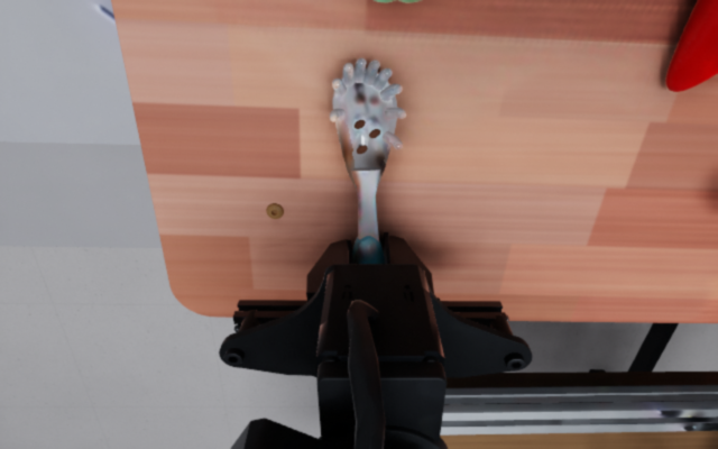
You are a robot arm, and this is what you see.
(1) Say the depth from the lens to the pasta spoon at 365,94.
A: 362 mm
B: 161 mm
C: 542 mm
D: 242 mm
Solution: B
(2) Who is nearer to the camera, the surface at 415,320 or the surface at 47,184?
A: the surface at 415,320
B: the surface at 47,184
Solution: A
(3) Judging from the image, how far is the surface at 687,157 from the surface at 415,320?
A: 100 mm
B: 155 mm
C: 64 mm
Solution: B
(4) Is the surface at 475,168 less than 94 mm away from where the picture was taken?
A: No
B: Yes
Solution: A
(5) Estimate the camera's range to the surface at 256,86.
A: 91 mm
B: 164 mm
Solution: B
